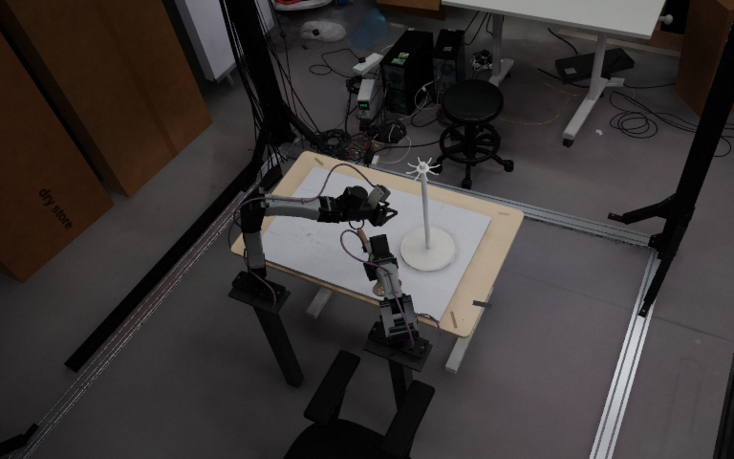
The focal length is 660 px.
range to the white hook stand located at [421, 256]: 2.41 meters.
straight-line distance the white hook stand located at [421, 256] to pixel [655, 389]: 1.16 meters.
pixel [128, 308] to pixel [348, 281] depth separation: 0.86 meters.
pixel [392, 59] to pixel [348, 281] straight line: 1.74 meters.
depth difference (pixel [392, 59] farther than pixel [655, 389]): 0.99 meters.
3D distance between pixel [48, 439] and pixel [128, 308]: 0.68 meters.
